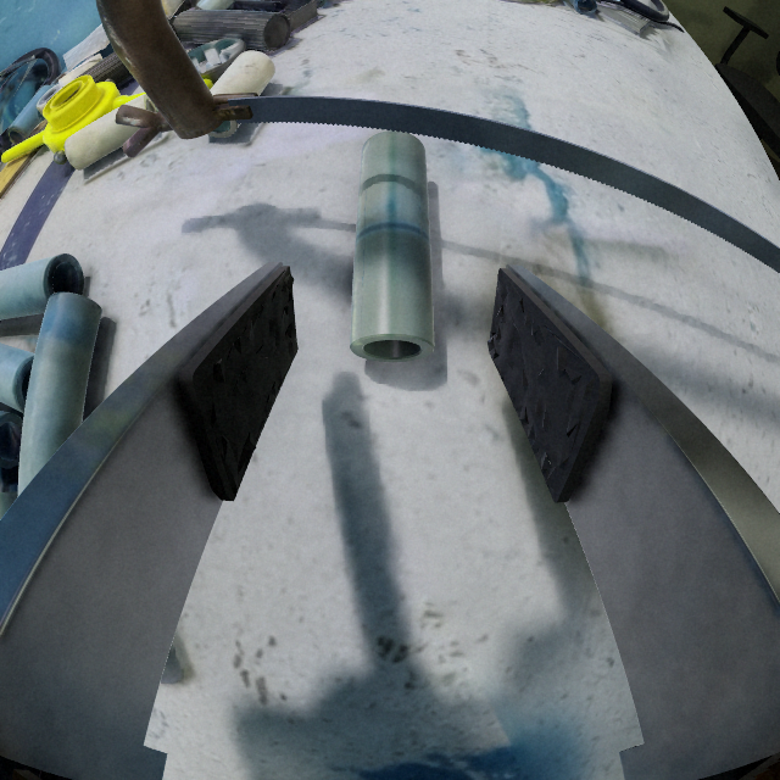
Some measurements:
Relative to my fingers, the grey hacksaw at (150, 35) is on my left.
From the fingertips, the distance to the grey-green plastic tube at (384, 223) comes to 3.4 cm.
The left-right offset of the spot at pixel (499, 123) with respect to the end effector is 2.8 cm right.
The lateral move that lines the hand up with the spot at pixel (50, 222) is 18.5 cm left.
